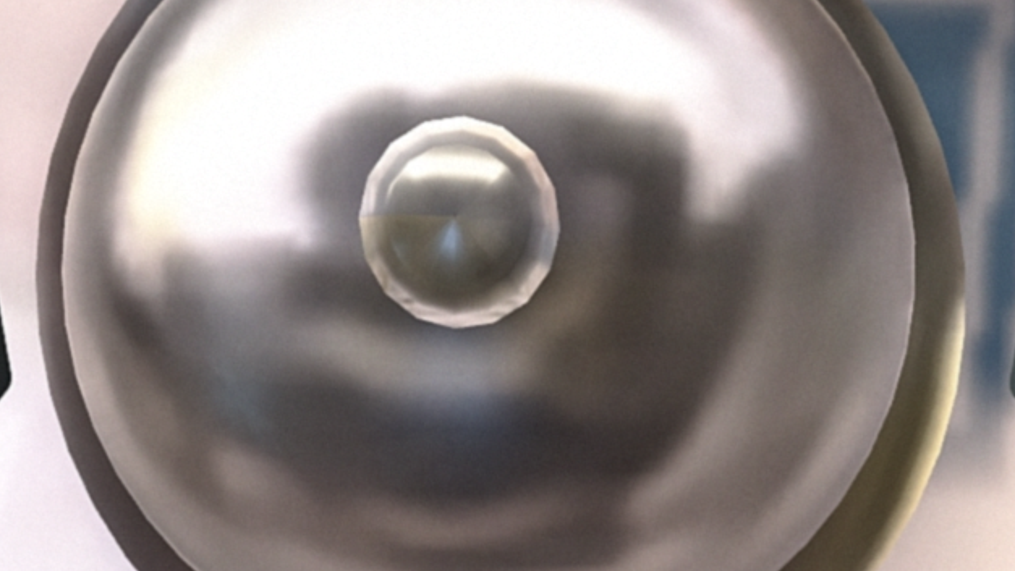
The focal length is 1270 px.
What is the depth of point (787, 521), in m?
0.097
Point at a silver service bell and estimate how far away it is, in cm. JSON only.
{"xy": [541, 363], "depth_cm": 8.5}
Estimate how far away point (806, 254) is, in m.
0.088
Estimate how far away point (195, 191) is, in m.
0.089
